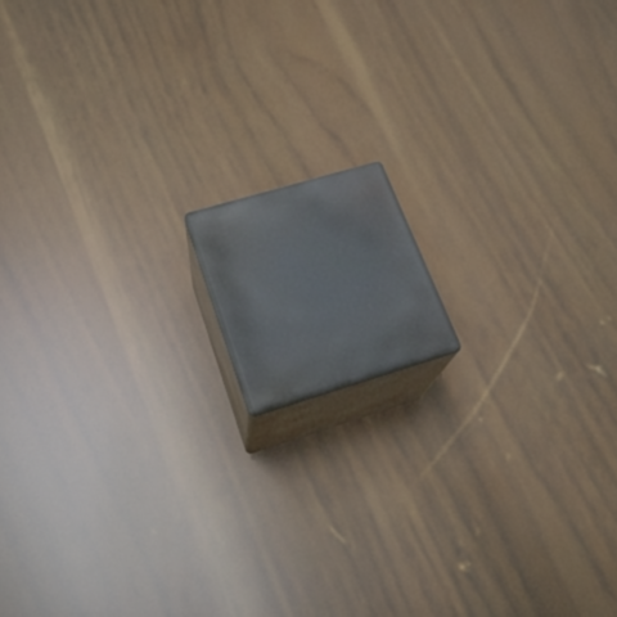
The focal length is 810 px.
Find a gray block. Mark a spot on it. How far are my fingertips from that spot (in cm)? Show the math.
Where the fingertips would meet: at (282, 295), depth ≈ 7.8 cm
Gray block: at (352, 325), depth ≈ 19.9 cm
Forward = object depth - fingertip depth = 19.9 - 7.8 = 12.1 cm
Right of the fingertips ≈ 1.7 cm
Down from the fingertips ≈ 0.6 cm
Straight-line distance = √(forward² + right² + down²) = √(12.1² + 1.7² + 0.6²) = 12.2 cm
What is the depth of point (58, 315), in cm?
24.6
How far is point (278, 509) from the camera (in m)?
0.229
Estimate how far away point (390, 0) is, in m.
0.297
